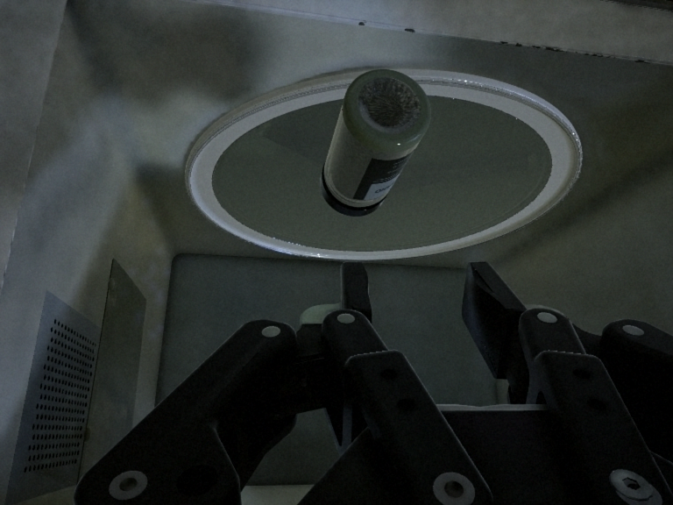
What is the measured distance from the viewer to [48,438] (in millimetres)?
218

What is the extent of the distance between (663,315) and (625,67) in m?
0.17

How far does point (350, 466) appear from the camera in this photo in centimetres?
8.1

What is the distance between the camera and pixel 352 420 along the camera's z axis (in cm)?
9.9

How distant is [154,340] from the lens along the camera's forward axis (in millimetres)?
448

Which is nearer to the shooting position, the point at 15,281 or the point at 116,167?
the point at 15,281

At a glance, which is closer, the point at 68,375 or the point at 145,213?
the point at 68,375

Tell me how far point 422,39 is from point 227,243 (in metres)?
0.31

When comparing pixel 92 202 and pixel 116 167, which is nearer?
pixel 92 202

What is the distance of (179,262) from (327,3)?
357 mm

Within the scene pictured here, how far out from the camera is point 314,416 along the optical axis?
491 mm

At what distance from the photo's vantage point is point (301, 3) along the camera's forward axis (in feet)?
0.71

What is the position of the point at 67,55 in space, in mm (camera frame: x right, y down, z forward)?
(-114, -84, 211)

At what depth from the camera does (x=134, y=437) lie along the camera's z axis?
0.08 m

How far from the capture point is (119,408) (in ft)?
1.09

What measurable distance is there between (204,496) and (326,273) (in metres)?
0.47

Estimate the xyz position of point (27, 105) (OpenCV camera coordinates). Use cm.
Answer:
(-11.2, -5.3, 18.0)

